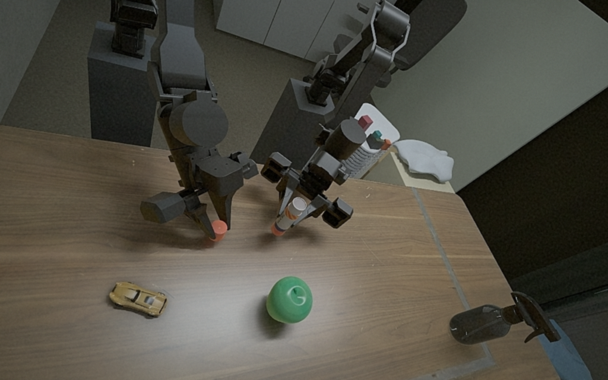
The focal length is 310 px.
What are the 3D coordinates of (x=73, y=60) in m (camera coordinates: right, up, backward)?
(-1.265, 0.708, -1.702)

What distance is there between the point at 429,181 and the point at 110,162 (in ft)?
5.227

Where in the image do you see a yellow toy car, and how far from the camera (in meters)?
[149, 300], 0.432 meters

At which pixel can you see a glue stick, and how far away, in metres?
(290, 216), 0.518 metres

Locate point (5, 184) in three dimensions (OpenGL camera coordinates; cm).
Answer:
(-42.6, 0.8, -44.4)

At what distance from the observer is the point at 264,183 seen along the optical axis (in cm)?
66.5

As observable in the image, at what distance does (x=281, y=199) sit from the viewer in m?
0.570

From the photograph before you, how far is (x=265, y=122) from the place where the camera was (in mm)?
2146

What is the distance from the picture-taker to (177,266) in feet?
1.598

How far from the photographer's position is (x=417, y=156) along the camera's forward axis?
5.508 ft

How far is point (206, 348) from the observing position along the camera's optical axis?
44.1cm

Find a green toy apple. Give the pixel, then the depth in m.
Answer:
[285, 309], 0.457 m

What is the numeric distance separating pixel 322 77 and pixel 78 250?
674 millimetres

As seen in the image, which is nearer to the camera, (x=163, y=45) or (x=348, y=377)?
(x=163, y=45)

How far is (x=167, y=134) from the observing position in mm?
438

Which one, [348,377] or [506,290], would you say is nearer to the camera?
[348,377]

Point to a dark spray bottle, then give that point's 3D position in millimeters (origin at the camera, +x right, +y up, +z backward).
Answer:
(474,331), at (338, -280, -617)

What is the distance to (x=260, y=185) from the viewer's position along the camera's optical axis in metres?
0.657

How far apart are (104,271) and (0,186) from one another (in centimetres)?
19.0

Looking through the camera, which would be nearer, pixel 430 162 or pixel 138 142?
pixel 138 142

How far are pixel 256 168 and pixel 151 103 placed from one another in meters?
0.419
